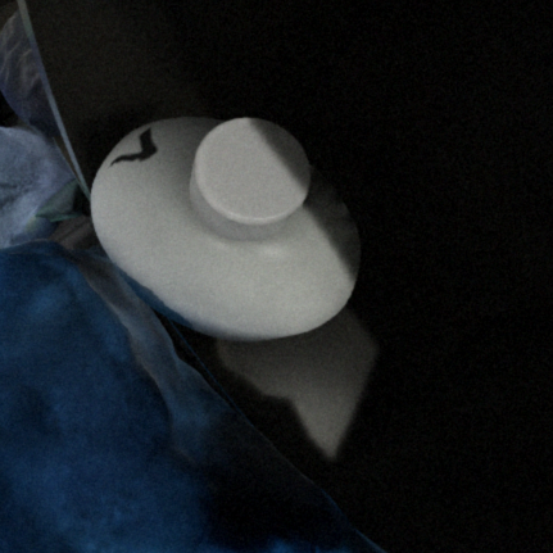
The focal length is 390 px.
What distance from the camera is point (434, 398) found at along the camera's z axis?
0.819 feet

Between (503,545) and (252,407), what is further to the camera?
(252,407)

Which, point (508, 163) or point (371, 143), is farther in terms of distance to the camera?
point (371, 143)

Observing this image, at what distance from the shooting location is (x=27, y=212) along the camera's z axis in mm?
243

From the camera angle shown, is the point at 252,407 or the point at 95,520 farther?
the point at 252,407

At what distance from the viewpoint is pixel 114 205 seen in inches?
5.37

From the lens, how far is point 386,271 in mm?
288

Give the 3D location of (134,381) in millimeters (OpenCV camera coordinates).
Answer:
(-41, 30, 105)

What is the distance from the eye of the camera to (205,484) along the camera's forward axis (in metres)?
0.109

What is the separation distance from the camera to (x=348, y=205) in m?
0.290

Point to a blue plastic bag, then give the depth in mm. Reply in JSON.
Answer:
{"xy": [95, 544], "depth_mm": 74}

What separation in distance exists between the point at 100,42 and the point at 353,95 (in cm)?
21.1

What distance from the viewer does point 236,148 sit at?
11.8 cm

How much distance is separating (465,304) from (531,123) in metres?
0.169

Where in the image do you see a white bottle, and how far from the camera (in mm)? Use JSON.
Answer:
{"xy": [258, 240], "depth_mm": 135}

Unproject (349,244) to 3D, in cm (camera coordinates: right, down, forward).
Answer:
(3.0, -1.3, 15.7)

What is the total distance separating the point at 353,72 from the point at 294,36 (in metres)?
0.085

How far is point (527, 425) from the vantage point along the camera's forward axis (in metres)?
0.158

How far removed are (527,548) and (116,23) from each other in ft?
0.771
